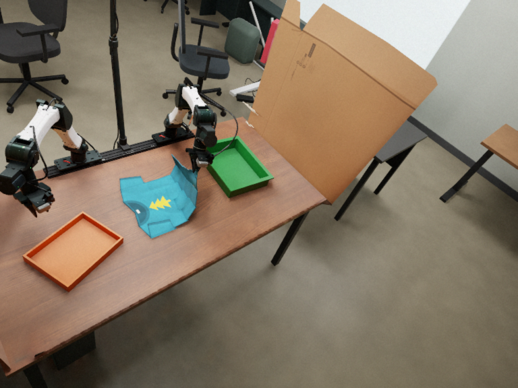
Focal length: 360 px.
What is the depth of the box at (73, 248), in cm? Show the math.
True size: about 28.6 cm
Edge pixels: (44, 275), (101, 223)
Size in pixels = sqrt((101 - 44)^2 + (275 - 223)^2) = 77 px
Distance = focal length * true size / size in pixels = 360 * 28.6 / 77 = 133.7 cm
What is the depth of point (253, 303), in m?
2.316
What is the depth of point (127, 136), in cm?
303.7
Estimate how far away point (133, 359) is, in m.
1.903
